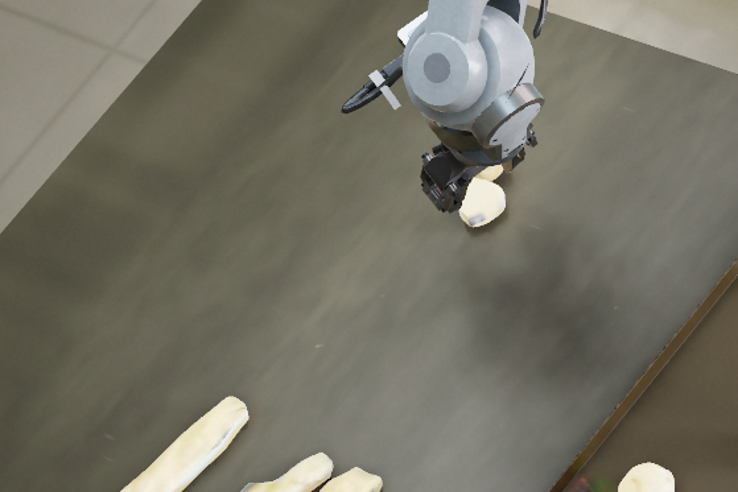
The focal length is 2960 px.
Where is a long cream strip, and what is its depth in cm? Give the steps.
Pixel: (177, 468)
Edge pixels: (158, 457), (186, 486)
Span in the image = sqrt((186 - 158)**2 + (486 - 457)**2) = 40 px
True span ~ 3.5 cm
Depth = focal length * true span / span in the image = 2960 * 3.5 / 40 = 259.0 cm
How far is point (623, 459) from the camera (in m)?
2.345
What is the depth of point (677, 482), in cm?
231.3
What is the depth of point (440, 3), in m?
2.162
